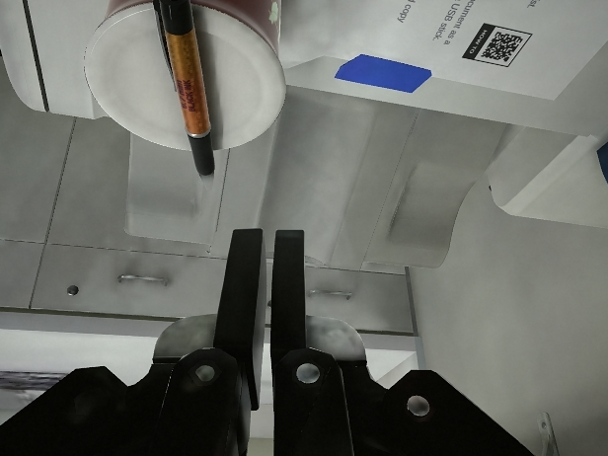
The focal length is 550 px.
- Check: the orange pen at x=179, y=46 nearer than 10 centimeters to camera? Format: JSON
- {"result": false}
- Of pixel x=519, y=240 and the drawer at x=122, y=281, is the latter farther from the camera? Format: JSON
- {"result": true}
- Could you work out the distance between the orange pen at x=179, y=46 and pixel x=505, y=244, in cm? Format: JSON
- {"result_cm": 96.6}
- How far is pixel x=391, y=6 from me, looking through this camera, in cm? Format: JSON
- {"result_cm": 32.7}
- Looking at this photo, would you say pixel x=71, y=404 is nearer to the camera than pixel x=505, y=244? Format: JSON
- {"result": true}
- Is pixel x=317, y=341 less than 20 centimeters from the camera? Format: JSON
- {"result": true}
- closer to camera: pixel x=178, y=79 or pixel x=84, y=171? Format: JSON
- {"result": "pixel x=178, y=79"}
